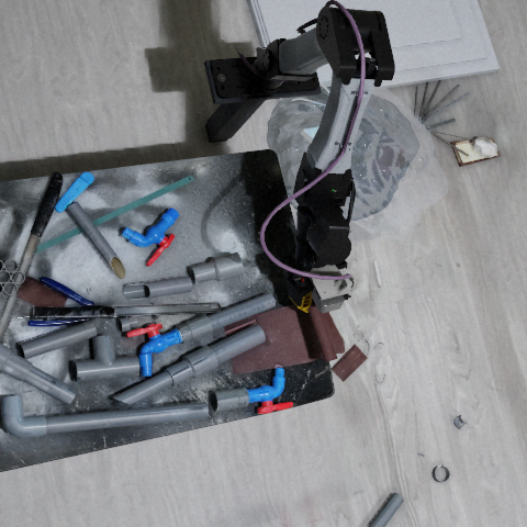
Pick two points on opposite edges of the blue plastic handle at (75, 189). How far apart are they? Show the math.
Actual span ≈ 8.8 cm
Endpoints: (55, 209), (91, 174)
Span in the image = √((91 - 55)² + (209 - 174)²) = 50 px
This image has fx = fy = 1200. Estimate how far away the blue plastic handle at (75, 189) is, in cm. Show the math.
Distance = focal length · actual span / span in the image = 1200 · 8.8 / 50 = 211.2 cm
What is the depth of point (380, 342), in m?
2.477
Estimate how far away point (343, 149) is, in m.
1.865
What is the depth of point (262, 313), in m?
2.085
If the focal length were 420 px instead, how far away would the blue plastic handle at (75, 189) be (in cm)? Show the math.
Distance = focal length · actual span / span in the image = 420 · 8.8 / 50 = 73.9 cm
